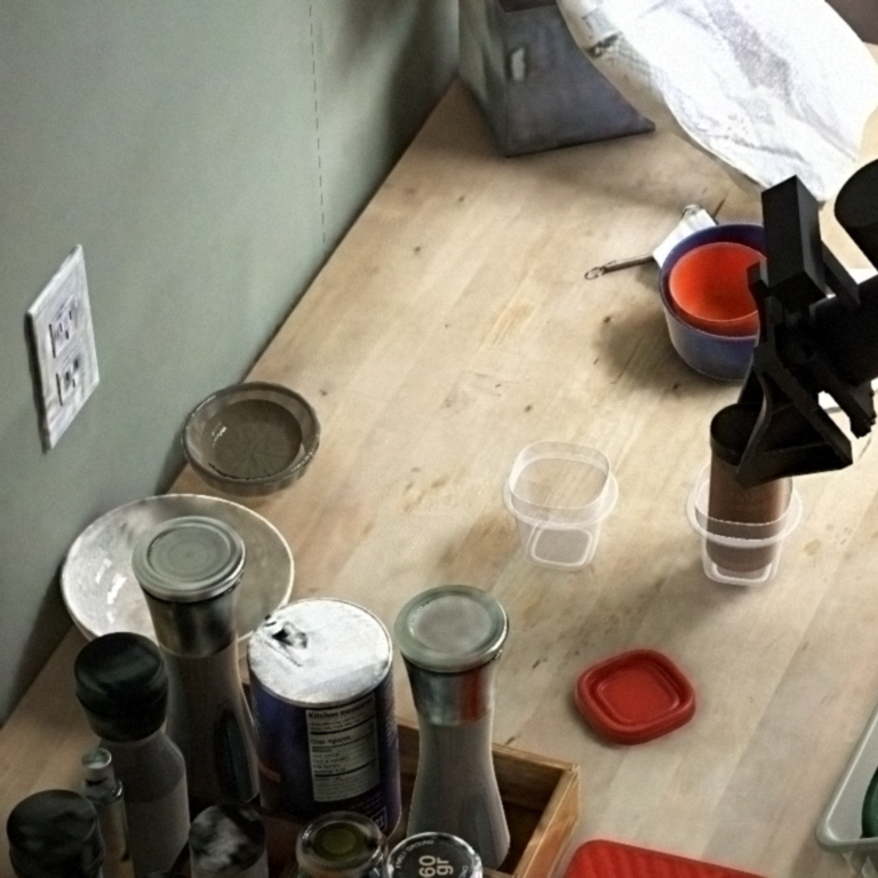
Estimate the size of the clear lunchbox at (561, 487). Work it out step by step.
True size ≈ 8.2 cm
Edges: (530, 562), (580, 444)
Apparent size = √((580 − 530)² + (562 − 444)²) = 128 px
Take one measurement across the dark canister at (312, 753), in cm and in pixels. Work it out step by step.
True size ≈ 8.4 cm
Edges: (256, 756), (398, 749)
Apparent size = √((398 − 256)² + (756 − 749)²) = 142 px
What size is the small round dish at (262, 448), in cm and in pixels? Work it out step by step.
True size ≈ 9.1 cm
Edges: (182, 439), (318, 439)
Apparent size = 318 − 182 = 136 px
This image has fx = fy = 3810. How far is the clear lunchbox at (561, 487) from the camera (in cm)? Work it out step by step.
Distance = focal length × true size ÷ apparent size = 3810 × 8.2 ÷ 128 = 244.1 cm
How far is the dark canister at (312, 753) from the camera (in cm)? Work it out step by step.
Distance = focal length × true size ÷ apparent size = 3810 × 8.4 ÷ 142 = 225.4 cm
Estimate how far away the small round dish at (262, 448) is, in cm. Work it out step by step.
Distance = focal length × true size ÷ apparent size = 3810 × 9.1 ÷ 136 = 254.9 cm
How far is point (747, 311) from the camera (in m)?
2.639
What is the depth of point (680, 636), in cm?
242.4
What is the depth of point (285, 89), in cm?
258.1
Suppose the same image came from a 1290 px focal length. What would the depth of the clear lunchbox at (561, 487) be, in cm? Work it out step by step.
Distance = focal length × true size ÷ apparent size = 1290 × 8.2 ÷ 128 = 82.6 cm
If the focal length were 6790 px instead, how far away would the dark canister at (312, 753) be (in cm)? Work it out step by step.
Distance = focal length × true size ÷ apparent size = 6790 × 8.4 ÷ 142 = 401.7 cm
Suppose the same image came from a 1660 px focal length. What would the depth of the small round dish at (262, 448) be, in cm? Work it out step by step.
Distance = focal length × true size ÷ apparent size = 1660 × 9.1 ÷ 136 = 111.1 cm
